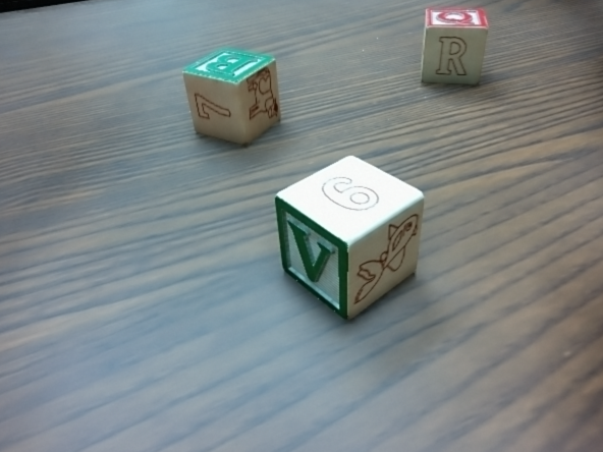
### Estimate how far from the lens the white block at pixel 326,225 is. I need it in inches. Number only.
5.1

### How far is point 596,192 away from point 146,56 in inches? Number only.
10.3

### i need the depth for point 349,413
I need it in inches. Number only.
4.8

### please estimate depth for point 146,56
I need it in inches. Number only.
12.4

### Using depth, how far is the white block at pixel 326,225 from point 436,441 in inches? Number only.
2.2

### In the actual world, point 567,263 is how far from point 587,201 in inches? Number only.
1.5

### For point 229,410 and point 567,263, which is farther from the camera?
point 567,263

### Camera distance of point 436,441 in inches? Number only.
4.5

